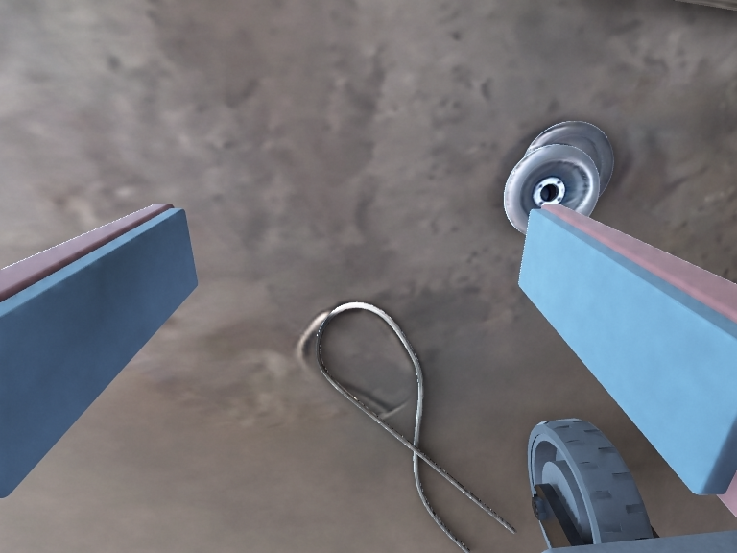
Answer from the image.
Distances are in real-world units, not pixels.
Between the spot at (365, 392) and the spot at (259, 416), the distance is one hundred twenty-seven millimetres.
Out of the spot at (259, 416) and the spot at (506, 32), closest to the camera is the spot at (506, 32).
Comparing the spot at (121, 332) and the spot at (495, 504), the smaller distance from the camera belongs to the spot at (121, 332).
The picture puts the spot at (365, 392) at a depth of four hundred sixty-eight millimetres.
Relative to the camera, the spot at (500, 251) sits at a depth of four hundred fifteen millimetres.
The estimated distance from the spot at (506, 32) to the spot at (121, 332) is three hundred eighty-seven millimetres.
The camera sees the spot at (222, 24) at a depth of three hundred thirty-six millimetres.
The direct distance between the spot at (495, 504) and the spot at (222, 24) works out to six hundred twenty-one millimetres.
